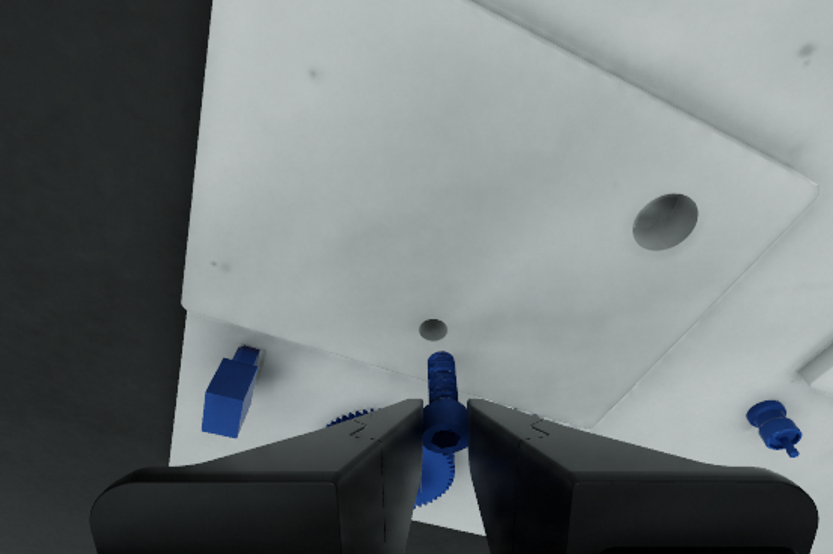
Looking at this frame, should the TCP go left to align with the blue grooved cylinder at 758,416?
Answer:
Nope
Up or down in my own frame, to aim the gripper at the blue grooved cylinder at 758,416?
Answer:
The gripper should go down.
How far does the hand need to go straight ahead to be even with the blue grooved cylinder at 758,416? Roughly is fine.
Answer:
6 cm or so.
